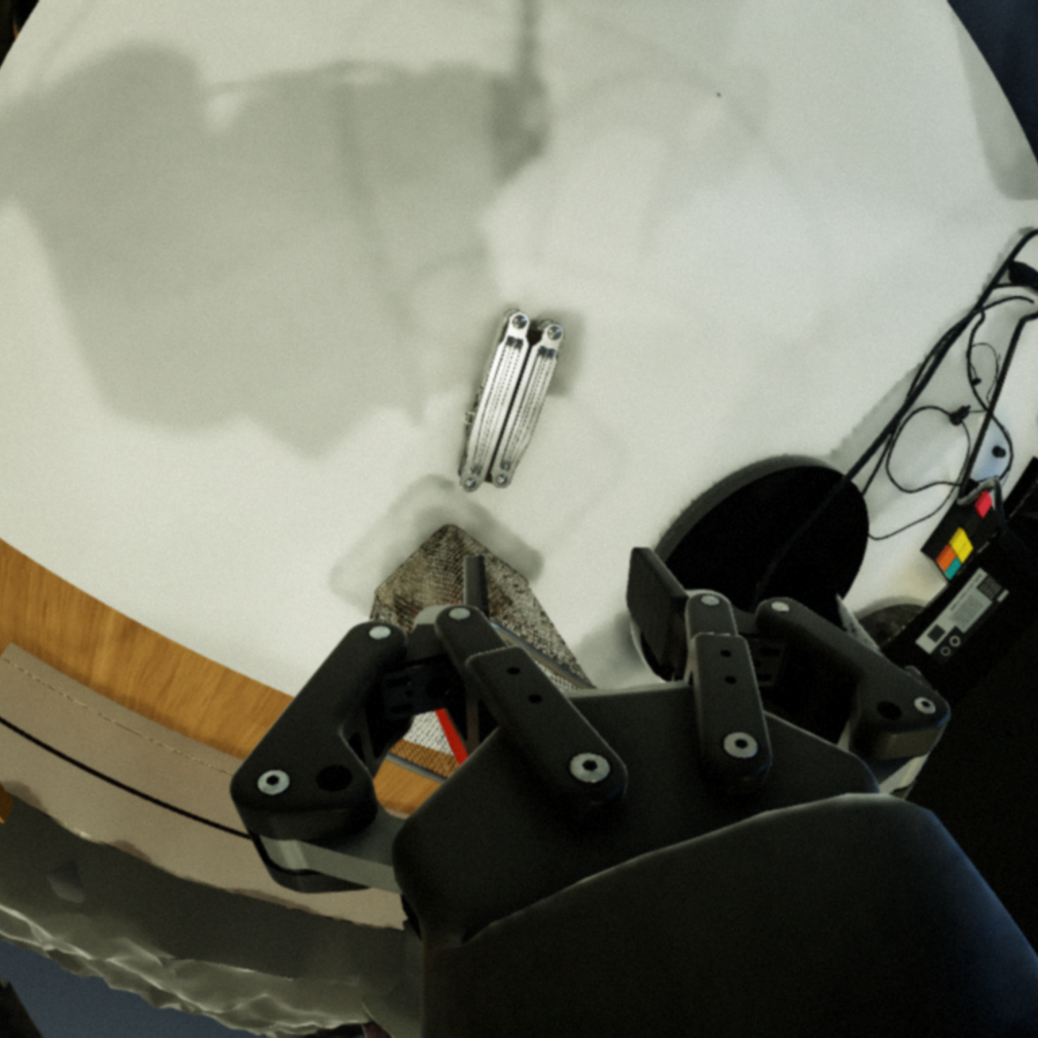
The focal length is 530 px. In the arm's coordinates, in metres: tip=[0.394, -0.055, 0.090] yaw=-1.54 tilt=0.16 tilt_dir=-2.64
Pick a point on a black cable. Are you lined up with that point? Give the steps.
Black cable: at (1034, 564)
Going straight down, the gripper lands at: (505, 452)
Error right in the image: about 0.314 m
Error up in the image: about -0.022 m
Image right, in the arm's axes = (cos(yaw), sin(yaw)) = (cos(-1.54), sin(-1.54)) = (0.031, -1.000)
Image up, in the arm's axes = (-sin(yaw), cos(yaw)) = (1.000, 0.031)
Move = error right * image right + error up * image up = 0.314 * (0.031, -1.000) + (-0.022) * (1.000, 0.031) = (-0.012, -0.315) m
Goal = tip + move = (0.394, -0.055) + (-0.012, -0.315) = (0.382, -0.370) m
Length of the move = sqrt((-0.012)^2 + (-0.315)^2) = 0.315 m
Lined up (within 0.02 m)? 0.315 >= 0.02, so no
